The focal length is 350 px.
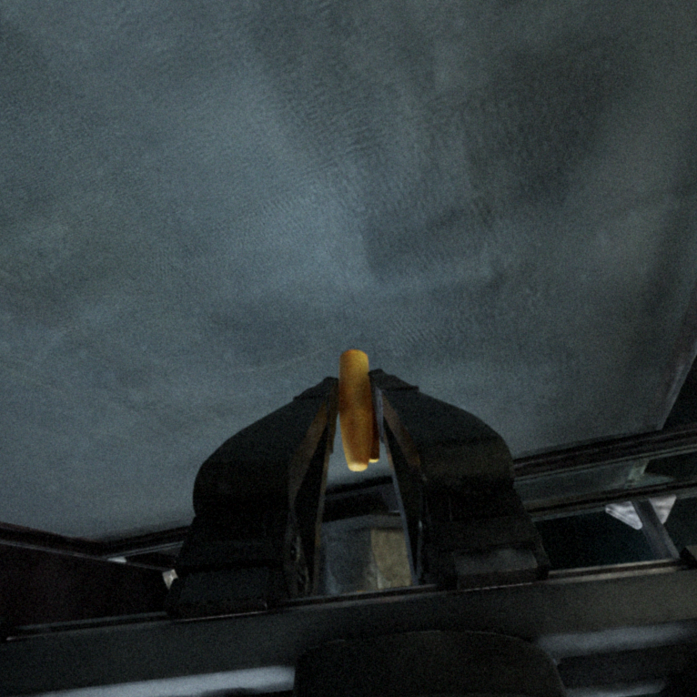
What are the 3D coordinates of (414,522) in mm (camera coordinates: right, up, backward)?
(20, -51, -101)

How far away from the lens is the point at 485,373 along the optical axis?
24.1cm

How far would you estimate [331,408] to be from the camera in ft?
0.431

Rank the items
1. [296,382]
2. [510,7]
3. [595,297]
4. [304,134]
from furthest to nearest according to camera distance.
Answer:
1. [296,382]
2. [595,297]
3. [304,134]
4. [510,7]

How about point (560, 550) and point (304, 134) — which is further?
point (560, 550)

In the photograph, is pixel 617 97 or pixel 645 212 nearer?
pixel 617 97

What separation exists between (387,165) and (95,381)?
23.2 cm

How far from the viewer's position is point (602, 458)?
318 mm

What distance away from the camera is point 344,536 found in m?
0.378

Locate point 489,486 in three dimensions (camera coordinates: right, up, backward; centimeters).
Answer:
(3.1, -3.0, -7.3)

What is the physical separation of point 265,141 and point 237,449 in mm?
112

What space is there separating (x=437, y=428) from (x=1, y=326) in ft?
0.808

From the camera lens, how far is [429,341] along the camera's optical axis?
0.710 ft

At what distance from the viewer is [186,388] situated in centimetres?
25.5

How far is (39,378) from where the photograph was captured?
24.6cm

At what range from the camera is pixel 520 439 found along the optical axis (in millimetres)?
319

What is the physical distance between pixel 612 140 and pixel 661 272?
0.283ft

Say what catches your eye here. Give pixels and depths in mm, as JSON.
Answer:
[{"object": "pen cap", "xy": [364, 429], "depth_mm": 130}]
